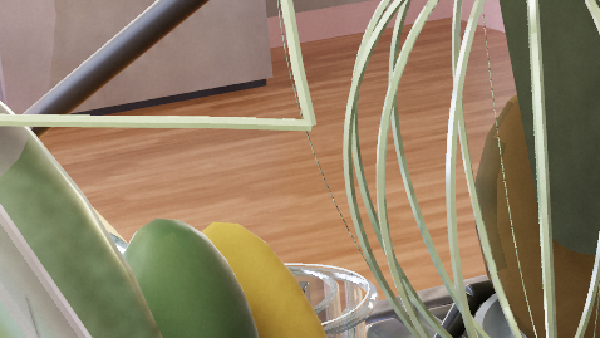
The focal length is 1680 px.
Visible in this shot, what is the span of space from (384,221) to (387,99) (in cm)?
2.4

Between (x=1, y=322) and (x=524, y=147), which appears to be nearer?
(x=1, y=322)

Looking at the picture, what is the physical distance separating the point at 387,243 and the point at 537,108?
0.043 metres

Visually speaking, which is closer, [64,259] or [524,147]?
[64,259]

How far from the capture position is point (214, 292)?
1.227 feet

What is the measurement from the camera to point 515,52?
0.412 metres

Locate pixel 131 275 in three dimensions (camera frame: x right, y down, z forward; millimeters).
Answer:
(-34, 22, 341)

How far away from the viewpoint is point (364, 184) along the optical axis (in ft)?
1.159

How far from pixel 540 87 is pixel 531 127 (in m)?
0.125

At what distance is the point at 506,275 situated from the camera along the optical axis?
467 millimetres

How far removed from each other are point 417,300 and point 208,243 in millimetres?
52

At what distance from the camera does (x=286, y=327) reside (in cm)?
40.3

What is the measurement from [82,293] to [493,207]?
0.567 ft

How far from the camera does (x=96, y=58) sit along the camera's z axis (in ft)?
4.786

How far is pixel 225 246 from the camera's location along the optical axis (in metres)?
0.401

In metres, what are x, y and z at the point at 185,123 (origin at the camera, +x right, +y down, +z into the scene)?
(-0.020, -0.008, 0.294)

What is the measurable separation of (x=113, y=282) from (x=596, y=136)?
14.3 cm

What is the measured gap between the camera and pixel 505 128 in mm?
477

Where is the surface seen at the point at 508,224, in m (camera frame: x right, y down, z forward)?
(0.058, 0.015, 0.469)

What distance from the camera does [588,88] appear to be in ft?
1.356
